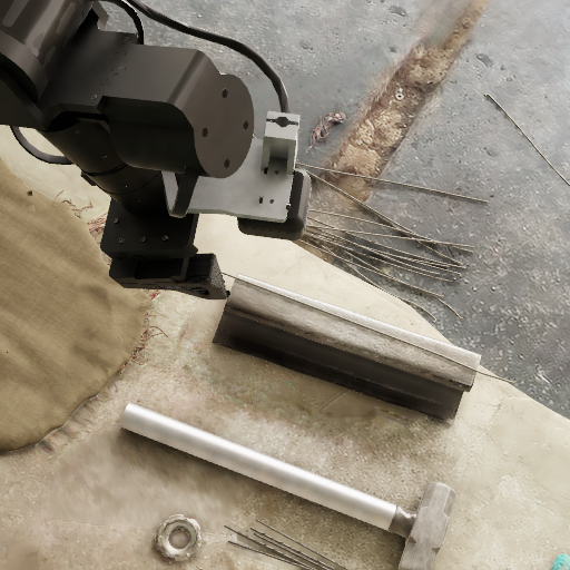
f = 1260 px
Does a 8.9 centimeters opening suffice to grasp the silver ring at <184, 521> across its width? Yes or no?
Yes
Let me know the depth of the grey metal bar at <282, 333>. Measure in centimeters.
117.6 centimeters
i need the depth for the silver ring at <184, 521>
Measure in centimeters.
110.1 centimeters
